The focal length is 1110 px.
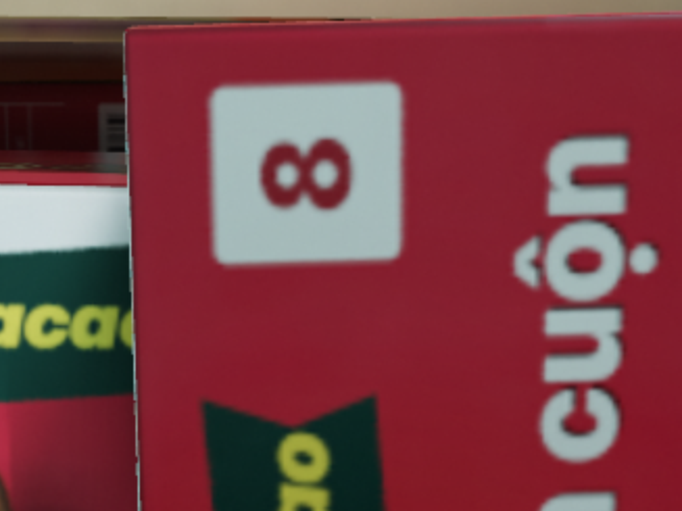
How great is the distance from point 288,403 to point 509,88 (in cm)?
3.5

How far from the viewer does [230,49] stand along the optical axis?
3.84 inches

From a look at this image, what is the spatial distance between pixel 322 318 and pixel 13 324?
2.18 inches

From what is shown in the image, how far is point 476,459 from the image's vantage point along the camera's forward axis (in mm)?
104

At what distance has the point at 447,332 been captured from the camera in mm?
102

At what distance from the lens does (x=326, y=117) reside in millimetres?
98

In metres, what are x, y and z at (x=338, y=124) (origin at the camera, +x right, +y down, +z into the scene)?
(0.000, -0.012, 0.099)

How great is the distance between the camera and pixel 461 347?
0.335 feet

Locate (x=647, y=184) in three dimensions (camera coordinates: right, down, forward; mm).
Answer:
(28, -6, 99)

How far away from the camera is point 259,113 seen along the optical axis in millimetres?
99

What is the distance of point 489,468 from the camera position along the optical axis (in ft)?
0.34

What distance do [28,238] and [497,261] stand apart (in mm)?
66

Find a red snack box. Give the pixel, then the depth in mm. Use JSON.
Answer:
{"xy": [522, 472], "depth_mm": 104}

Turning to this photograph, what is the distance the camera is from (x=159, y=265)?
10.1cm
